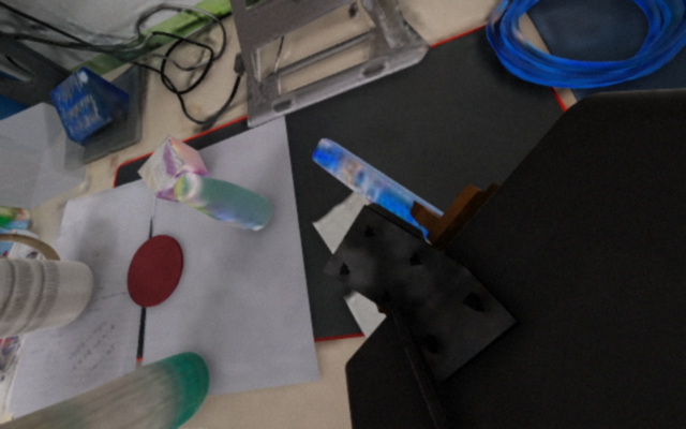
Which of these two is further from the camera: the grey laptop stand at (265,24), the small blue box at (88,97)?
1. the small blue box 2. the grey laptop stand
1
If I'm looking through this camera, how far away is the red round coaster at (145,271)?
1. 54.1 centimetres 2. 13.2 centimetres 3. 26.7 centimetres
3
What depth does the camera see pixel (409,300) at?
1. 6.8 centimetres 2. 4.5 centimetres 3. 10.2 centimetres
1
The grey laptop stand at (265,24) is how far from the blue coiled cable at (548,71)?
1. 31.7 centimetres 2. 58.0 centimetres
1
